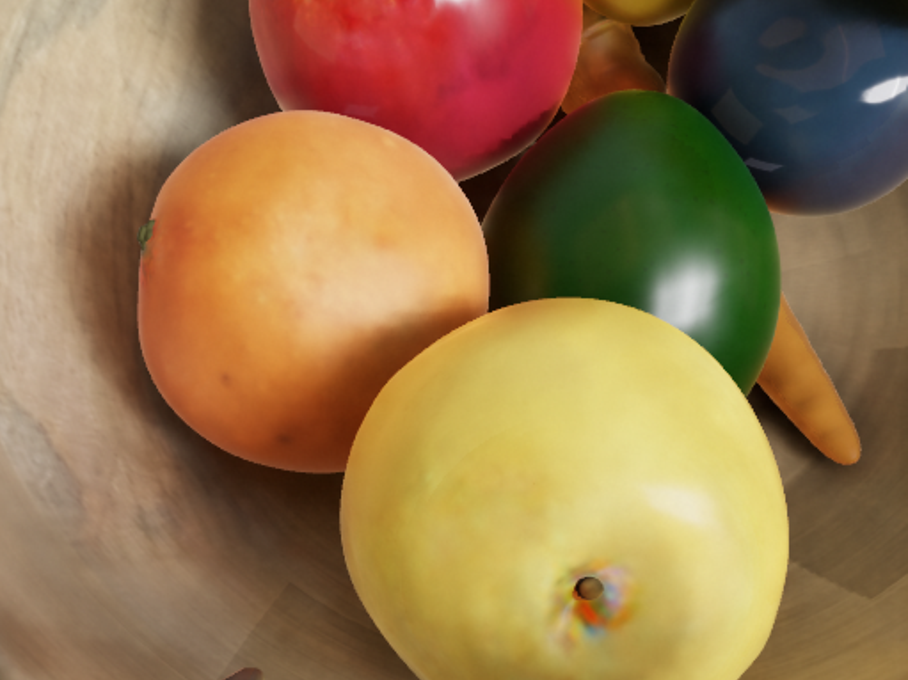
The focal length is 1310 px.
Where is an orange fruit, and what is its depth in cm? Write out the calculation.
Position in the image: (308, 281)
Endpoints: (176, 413), (416, 145)
Size in the image = sqrt((416 - 176)**2 + (413 - 145)**2) = 360 px
Actual size ~ 7.1 cm
Depth = focal length * actual size / size in the image = 1310 * 7.1 / 360 = 25.8 cm
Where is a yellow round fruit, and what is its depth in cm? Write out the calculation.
Position in the image: (549, 444)
Endpoints: (391, 646), (750, 406)
Size in the image = sqrt((750 - 391)**2 + (646 - 406)**2) = 432 px
Actual size ~ 6.9 cm
Depth = focal length * actual size / size in the image = 1310 * 6.9 / 432 = 20.9 cm
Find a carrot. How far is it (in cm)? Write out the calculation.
Position in the image: (836, 432)
Endpoints: (773, 401), (826, 372)
Size in the image = sqrt((826 - 773)**2 + (401 - 372)**2) = 60 px
Actual size ~ 1.3 cm
Depth = focal length * actual size / size in the image = 1310 * 1.3 / 60 = 28.4 cm
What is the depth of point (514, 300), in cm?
26.6
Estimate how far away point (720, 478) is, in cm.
19.4
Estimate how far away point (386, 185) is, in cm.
24.9
